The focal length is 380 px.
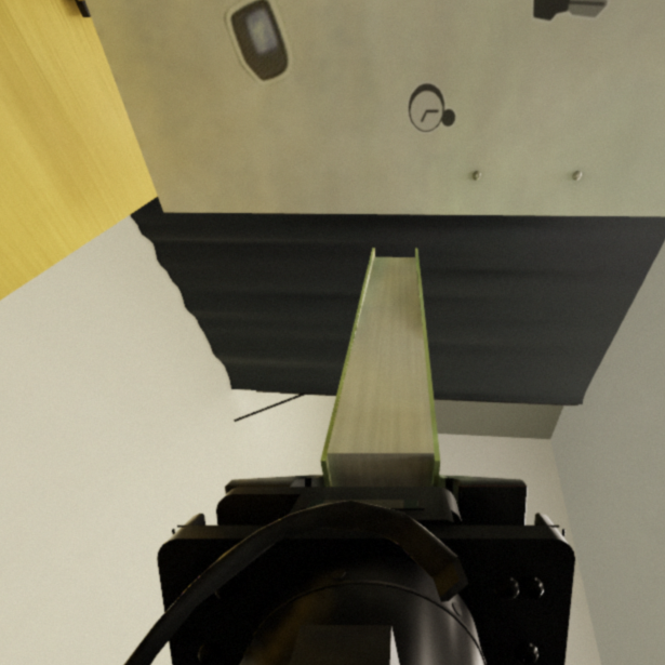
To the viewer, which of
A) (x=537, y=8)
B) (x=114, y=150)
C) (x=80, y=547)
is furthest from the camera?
(x=80, y=547)

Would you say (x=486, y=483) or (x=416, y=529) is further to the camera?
(x=486, y=483)

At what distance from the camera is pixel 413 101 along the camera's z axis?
14.64 inches

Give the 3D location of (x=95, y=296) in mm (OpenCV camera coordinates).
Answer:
(-769, -77, 1563)

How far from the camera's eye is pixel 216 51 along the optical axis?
15.96 inches

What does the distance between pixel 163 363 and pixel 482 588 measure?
1922 millimetres

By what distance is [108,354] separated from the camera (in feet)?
5.21

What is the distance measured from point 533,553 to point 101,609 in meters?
1.90

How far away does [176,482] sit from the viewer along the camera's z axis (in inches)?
73.77

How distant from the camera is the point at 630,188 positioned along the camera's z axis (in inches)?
13.47

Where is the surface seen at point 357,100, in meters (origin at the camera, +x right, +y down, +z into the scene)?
(0.035, -0.198, 0.386)

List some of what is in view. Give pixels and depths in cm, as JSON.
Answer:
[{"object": "light green book", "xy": [397, 380], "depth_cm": 16.7}]

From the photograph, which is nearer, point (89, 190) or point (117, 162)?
point (89, 190)

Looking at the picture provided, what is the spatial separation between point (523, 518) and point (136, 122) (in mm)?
491

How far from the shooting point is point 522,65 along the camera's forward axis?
0.34 metres

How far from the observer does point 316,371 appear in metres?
2.15

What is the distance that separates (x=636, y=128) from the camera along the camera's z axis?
324mm

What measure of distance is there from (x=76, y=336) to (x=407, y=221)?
1.20 m
